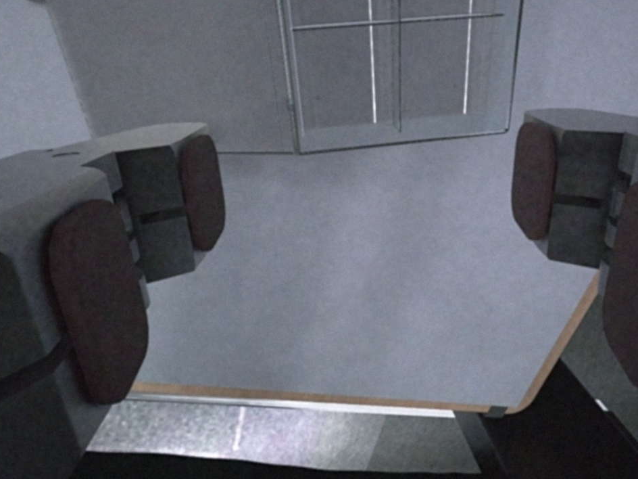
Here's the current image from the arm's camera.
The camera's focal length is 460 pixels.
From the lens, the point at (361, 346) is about 38 cm away.
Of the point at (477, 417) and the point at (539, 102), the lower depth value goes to the point at (539, 102).
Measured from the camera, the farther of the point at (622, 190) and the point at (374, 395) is the point at (374, 395).
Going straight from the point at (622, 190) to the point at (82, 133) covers 28 cm.
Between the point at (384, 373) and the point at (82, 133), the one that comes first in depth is the point at (82, 133).
